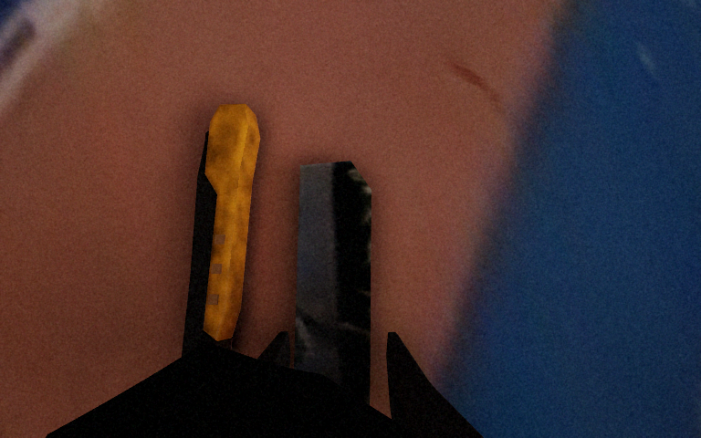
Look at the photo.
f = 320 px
From where this photo was taken, how far away is the yellow utility knife at (x=207, y=293)? Roughly is fine. 13 cm, roughly.
Is the gap between the camera and the dark flat bar at (x=328, y=199) smaller than 30 cm? Yes or no? Yes.
From the camera, how far is the spot at (x=451, y=435)? Roughly is fine. About 7 cm from the camera.
What's the distance to the spot at (x=348, y=327) from the camera position? Roughly is fine. 13 cm, roughly.
